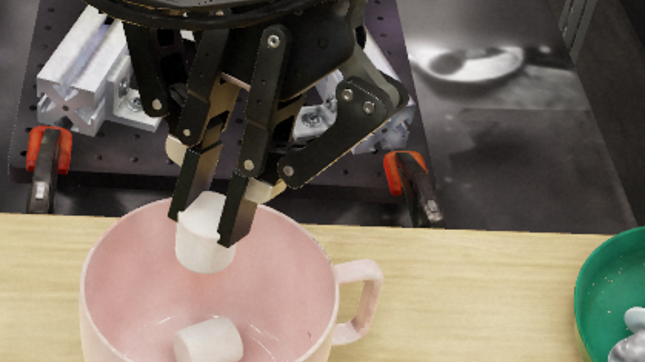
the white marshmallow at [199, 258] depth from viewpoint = 20 inches
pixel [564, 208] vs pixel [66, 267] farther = Pixel [564, 208]
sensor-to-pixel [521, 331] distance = 26 inches
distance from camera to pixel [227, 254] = 20 inches
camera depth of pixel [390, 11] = 38 inches
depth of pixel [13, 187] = 30 inches
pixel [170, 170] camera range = 31 inches
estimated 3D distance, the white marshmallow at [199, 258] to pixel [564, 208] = 16 inches
